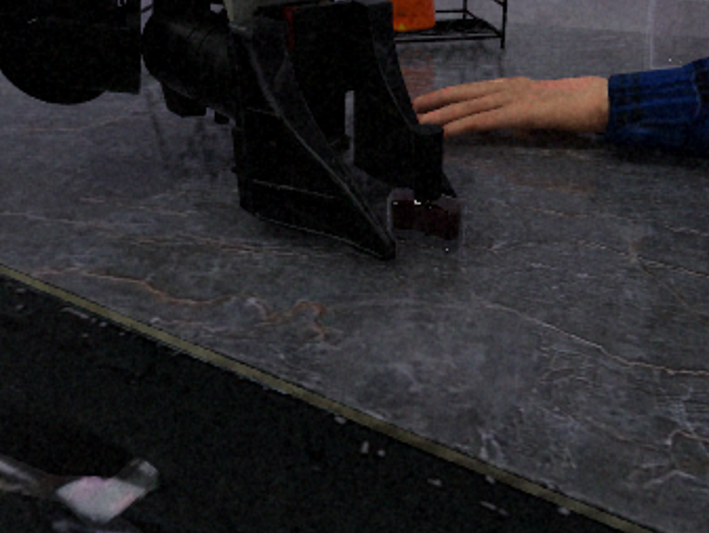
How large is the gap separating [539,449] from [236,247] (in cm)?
18.0

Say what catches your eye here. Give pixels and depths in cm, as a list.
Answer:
- dark red nail polish bottle (440,215): 25.4 cm
- black wire rack (461,28): 62.6 cm

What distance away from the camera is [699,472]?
16.1 centimetres

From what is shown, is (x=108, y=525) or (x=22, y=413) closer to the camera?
(x=108, y=525)

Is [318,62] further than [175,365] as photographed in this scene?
Yes

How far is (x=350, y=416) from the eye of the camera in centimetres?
19.9

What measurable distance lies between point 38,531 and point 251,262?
0.135m

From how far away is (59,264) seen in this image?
28.5cm

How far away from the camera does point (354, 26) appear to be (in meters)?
0.272

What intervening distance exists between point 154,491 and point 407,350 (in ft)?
0.316

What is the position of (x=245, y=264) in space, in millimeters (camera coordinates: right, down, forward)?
(-52, -3, 272)

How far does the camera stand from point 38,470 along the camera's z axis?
0.185 metres

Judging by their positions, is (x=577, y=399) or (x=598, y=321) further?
(x=598, y=321)

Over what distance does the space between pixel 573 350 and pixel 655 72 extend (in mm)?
239

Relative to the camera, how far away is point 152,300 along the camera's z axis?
0.255m

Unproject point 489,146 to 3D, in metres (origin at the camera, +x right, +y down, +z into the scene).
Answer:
(0.102, -0.090, 0.370)

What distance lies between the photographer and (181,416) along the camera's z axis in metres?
0.198

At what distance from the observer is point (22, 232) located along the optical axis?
314mm
